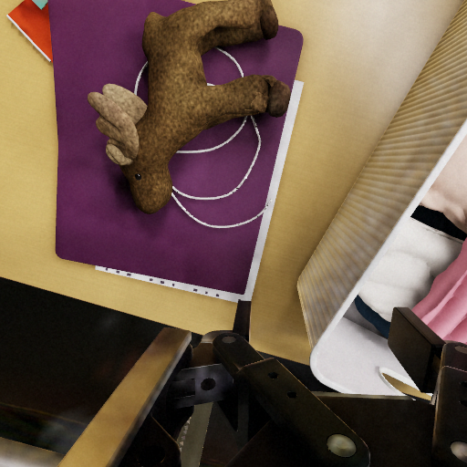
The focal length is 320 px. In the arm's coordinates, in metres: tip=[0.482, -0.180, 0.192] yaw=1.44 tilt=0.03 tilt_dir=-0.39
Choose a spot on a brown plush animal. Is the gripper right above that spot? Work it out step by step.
Brown plush animal: pixel (170, 122)
Going straight down, the gripper lands at: (288, 227)
Gap right in the image ≈ -0.120 m
Gap up in the image ≈ 0.106 m
Image right, in the arm's axes = (cos(yaw), sin(yaw)) = (cos(1.44), sin(1.44)) = (0.130, 0.991)
Image up, in the arm's axes = (-sin(yaw), cos(yaw)) = (-0.991, 0.130)
Move = gap right × image right + gap up × image up = -0.120 × (0.130, 0.991) + 0.106 × (-0.991, 0.130) = (-0.121, -0.105) m
Target = tip + move = (0.482, -0.180) + (-0.121, -0.105) = (0.361, -0.285) m
Distance to move = √((-0.121)² + (-0.105)²) = 0.160 m
Lined up (within 0.02 m)? 0.160 ≥ 0.02, so no
